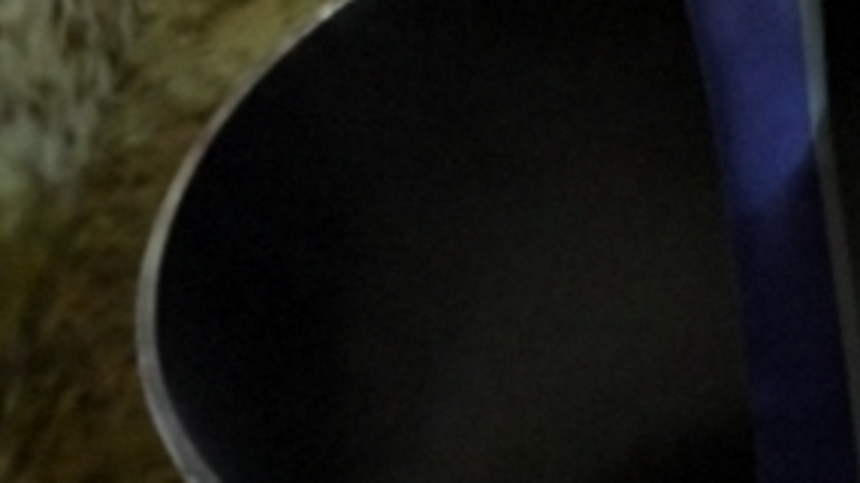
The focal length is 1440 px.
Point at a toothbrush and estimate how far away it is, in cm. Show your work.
Pixel: (740, 19)
Edge pixels: (706, 89), (823, 70)
Apparent size = √((823 - 706)² + (89 - 70)²) = 119 px
Actual size ≈ 1.0 cm
Depth = focal length · actual size / apparent size = 1440 · 1.0 / 119 = 12.1 cm
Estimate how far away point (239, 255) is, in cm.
13.5
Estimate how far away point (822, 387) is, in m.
0.14
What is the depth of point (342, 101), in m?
0.14
